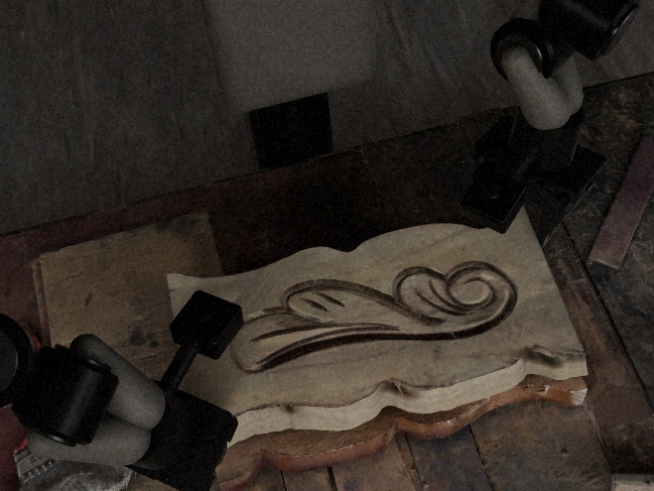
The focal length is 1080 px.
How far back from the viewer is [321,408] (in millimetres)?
886

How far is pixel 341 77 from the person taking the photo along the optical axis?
113.4 centimetres

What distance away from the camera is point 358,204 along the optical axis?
43.97 inches

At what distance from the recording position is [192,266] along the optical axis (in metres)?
1.076

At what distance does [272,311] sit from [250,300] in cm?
2.3

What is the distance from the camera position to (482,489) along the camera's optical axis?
3.027 feet

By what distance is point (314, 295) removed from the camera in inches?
37.68

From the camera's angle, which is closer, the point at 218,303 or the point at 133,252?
the point at 218,303

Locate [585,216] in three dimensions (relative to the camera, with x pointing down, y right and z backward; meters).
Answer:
(-0.029, 0.258, -1.080)

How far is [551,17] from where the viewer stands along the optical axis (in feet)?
2.745

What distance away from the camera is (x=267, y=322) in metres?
0.941

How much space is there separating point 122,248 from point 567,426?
469mm

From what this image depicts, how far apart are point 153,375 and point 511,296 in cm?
33.7

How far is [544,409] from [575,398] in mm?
30

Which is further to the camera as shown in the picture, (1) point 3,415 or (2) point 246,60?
(2) point 246,60

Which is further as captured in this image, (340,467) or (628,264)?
(628,264)

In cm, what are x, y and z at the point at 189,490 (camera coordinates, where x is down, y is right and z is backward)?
(17.8, -10.0, -78.8)
